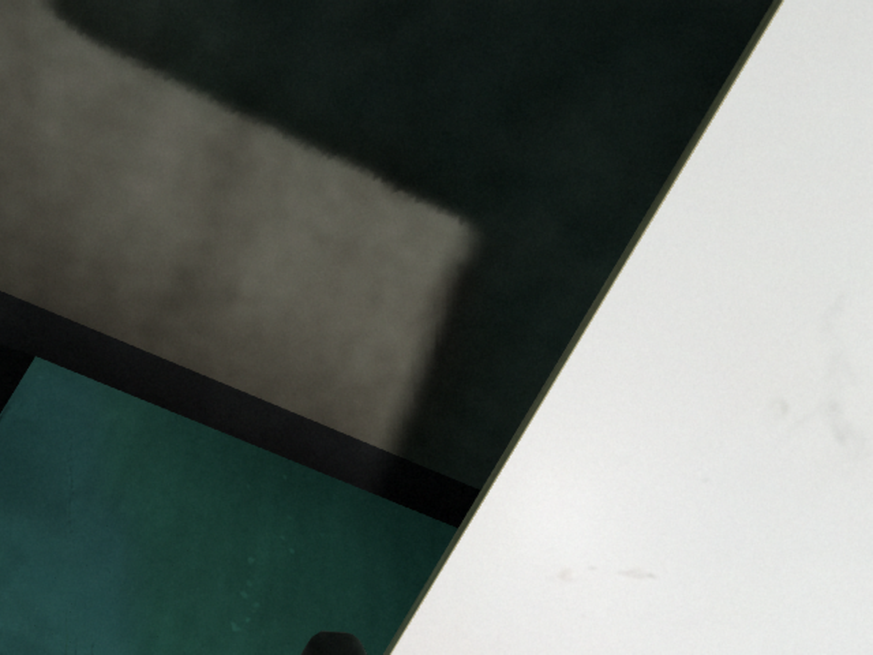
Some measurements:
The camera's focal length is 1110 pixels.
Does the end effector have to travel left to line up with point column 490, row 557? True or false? false
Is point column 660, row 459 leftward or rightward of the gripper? right
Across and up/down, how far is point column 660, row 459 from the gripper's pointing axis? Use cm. 10.2 cm to the right, then 11.2 cm down
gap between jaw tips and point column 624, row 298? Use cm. 25.1 cm
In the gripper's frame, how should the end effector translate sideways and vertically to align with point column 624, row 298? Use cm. 8.4 cm to the right, then 5.3 cm down
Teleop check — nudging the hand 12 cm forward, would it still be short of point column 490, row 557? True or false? true
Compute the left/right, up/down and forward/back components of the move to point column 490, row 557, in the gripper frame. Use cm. 4.7 cm to the right, then 15.2 cm down, then 23.2 cm forward
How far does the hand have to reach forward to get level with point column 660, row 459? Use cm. 23.1 cm
